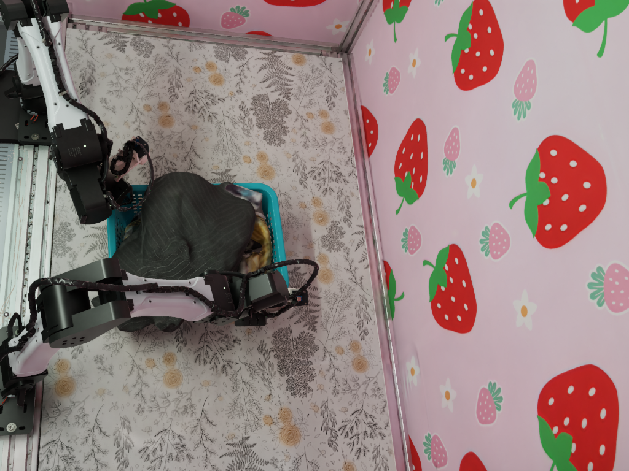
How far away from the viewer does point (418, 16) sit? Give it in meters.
Approx. 1.44m
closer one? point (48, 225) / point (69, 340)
Point (69, 340)
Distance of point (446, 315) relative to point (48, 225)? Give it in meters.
Approx. 0.84m
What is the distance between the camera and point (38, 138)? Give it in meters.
Approx. 1.40m
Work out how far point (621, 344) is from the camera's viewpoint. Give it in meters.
Approx. 0.83m
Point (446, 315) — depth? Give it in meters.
Approx. 1.28m
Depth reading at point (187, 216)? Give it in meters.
Approx. 1.25m
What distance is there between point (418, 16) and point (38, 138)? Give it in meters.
Approx. 0.87m
